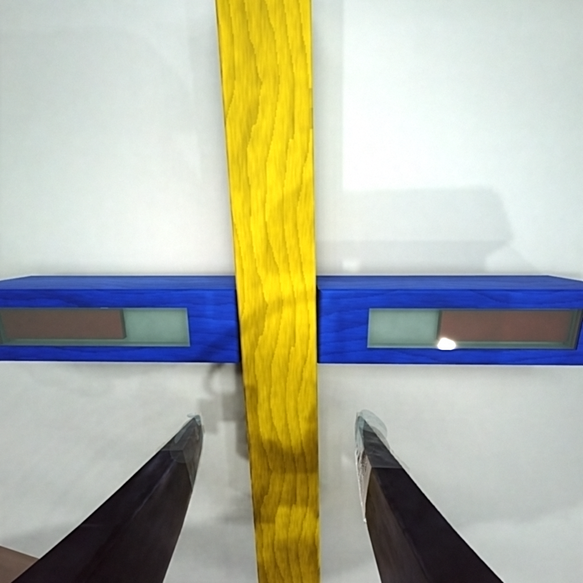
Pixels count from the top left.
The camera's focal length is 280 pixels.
- the long blue block seen at [537, 323] alignment move from the tool axis: Right 3.3 inches, up 1.7 inches
- the yellow bar seen at [285, 142] alignment move from the tool axis: Right 0.1 inches, up 3.8 inches
- point [133, 139] alignment move from the tool axis: Left 2.5 inches, up 4.0 inches
- point [206, 522] alignment move from the tool axis: Left 1.7 inches, down 3.6 inches
- point [327, 155] alignment move from the tool axis: Right 0.7 inches, up 3.7 inches
- remaining end effector advance to the yellow bar seen at [285, 142]: 0.6 inches
- point [133, 139] depth along approach from the fingertips: 2.1 inches
- forward gap from the gripper tips along the approach axis to point [206, 522]: 0.7 inches
